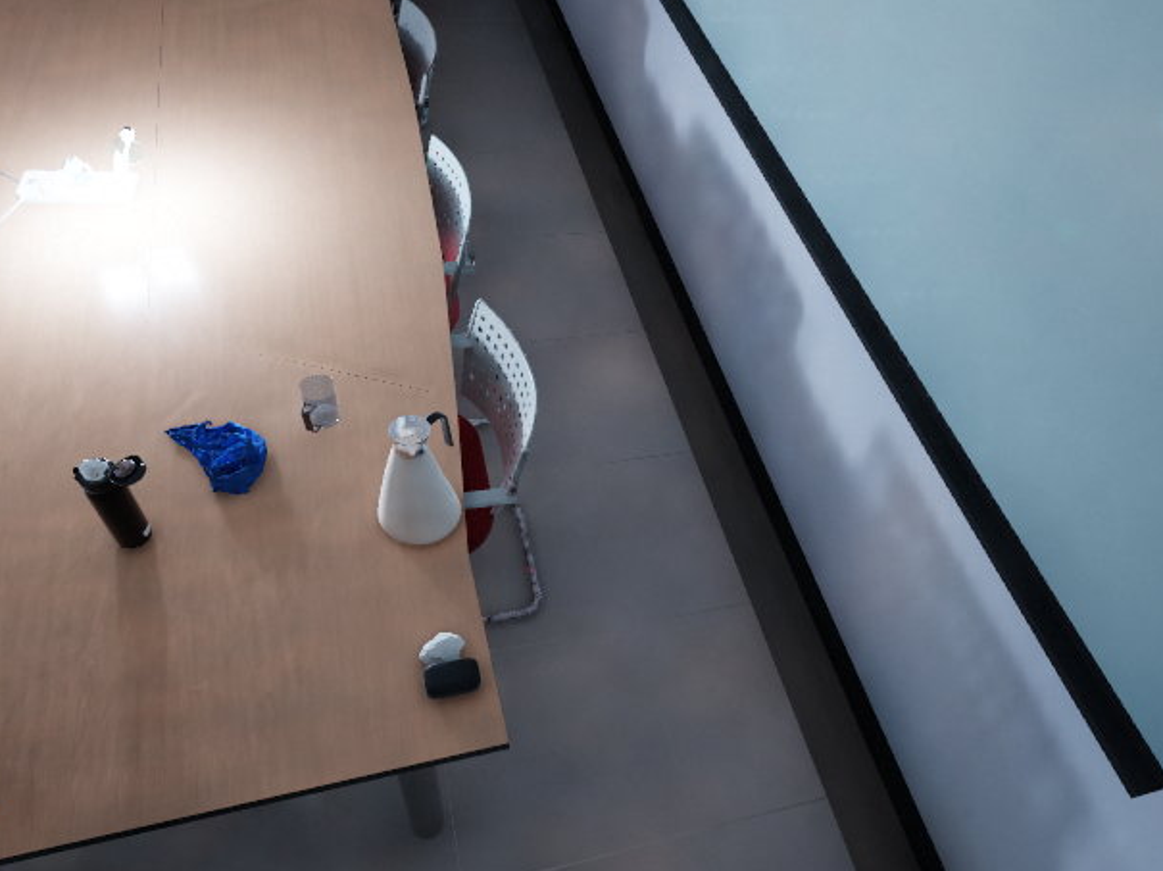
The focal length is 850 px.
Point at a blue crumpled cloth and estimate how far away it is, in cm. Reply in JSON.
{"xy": [241, 456], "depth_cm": 176.4}
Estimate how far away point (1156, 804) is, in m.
1.462
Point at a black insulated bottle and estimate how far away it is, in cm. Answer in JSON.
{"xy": [120, 522], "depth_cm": 157.8}
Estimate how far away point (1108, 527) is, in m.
1.450
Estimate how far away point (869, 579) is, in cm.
227.5
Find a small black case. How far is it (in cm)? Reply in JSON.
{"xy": [448, 685], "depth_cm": 152.8}
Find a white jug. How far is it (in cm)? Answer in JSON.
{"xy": [408, 508], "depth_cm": 166.1}
